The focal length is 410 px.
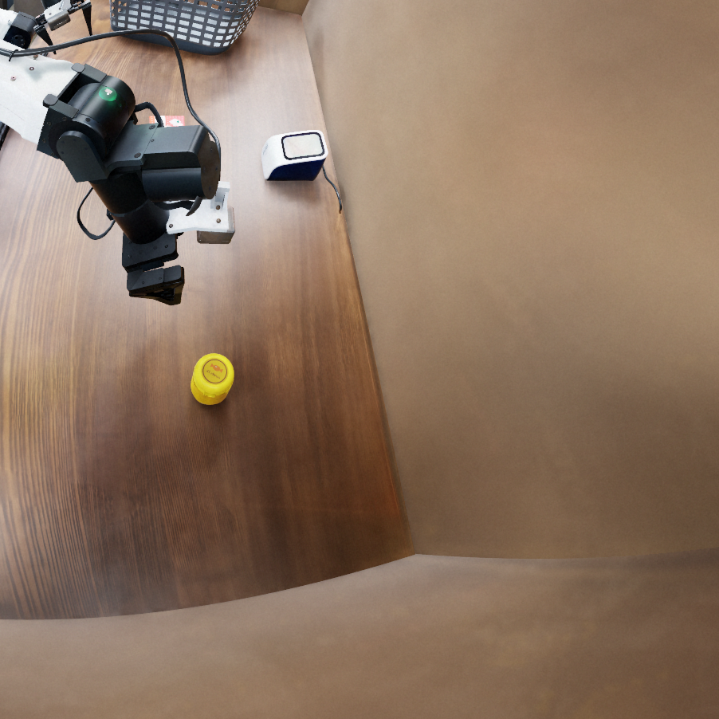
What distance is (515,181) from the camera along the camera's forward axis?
0.434 meters

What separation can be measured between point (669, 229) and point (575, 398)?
0.646 feet

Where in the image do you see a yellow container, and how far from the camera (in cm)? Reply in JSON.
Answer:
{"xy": [210, 377], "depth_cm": 51.6}

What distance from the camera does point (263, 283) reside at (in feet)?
2.295

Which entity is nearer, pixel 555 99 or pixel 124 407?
pixel 555 99

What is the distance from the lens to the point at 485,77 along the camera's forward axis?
0.446 metres

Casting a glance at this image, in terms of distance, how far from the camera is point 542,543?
1.386 feet

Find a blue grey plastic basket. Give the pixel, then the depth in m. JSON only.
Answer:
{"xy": [213, 33], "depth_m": 0.737}

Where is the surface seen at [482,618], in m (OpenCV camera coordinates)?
(0.105, 0.221, 0.292)

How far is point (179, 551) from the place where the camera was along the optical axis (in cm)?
50.7

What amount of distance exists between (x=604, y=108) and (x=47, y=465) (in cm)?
81.5

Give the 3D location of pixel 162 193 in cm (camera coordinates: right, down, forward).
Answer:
(-17.8, -15.0, 32.2)

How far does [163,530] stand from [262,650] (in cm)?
28.1

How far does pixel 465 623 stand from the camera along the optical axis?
29.0 centimetres

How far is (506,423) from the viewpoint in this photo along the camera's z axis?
47.8cm

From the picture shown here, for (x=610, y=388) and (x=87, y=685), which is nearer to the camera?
(x=87, y=685)

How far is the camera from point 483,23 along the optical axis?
42.7cm

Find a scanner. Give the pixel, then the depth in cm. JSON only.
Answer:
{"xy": [284, 159], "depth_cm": 72.9}

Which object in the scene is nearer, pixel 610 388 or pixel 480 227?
pixel 610 388

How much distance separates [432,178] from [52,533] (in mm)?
761
